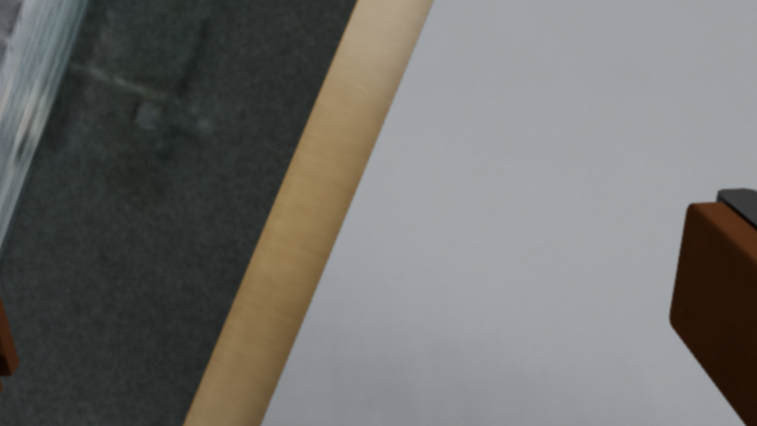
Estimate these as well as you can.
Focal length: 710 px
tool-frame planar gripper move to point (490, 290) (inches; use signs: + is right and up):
(2.0, -3.8)
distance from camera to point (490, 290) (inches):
10.0
